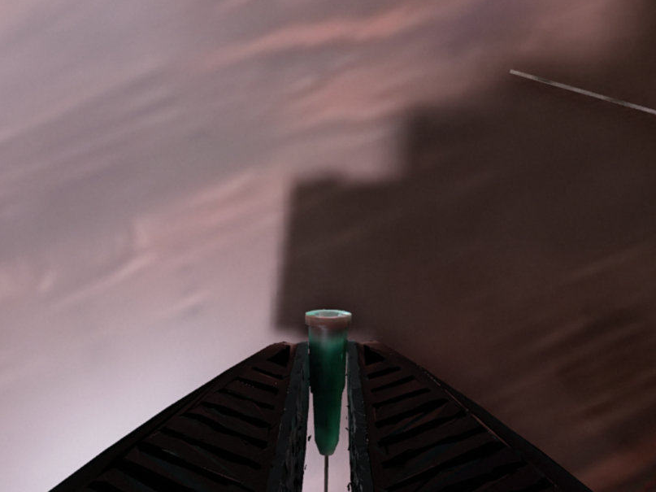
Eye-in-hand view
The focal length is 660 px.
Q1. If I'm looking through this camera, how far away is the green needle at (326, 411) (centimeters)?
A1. The distance between the camera and the green needle at (326, 411) comes out to 9 cm.

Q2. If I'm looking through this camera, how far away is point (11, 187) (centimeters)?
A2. The distance between the camera and point (11, 187) comes out to 13 cm.

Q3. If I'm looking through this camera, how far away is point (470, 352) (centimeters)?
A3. The distance between the camera and point (470, 352) comes out to 13 cm.

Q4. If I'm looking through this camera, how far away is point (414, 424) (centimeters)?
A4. The distance between the camera and point (414, 424) comes out to 7 cm.

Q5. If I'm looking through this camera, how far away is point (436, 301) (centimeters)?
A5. The distance between the camera and point (436, 301) comes out to 13 cm.

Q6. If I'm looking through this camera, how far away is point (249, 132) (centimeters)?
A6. The distance between the camera and point (249, 132) comes out to 13 cm.

